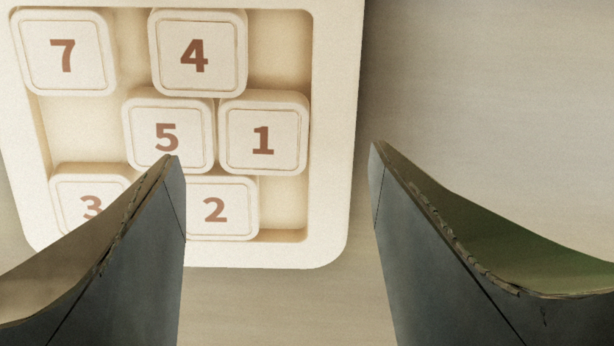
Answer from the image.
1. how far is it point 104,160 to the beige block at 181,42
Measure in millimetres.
approx 57 millimetres
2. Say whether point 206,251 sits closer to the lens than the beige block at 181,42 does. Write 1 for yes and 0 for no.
0
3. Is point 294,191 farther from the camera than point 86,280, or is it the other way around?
Point 294,191 is farther.
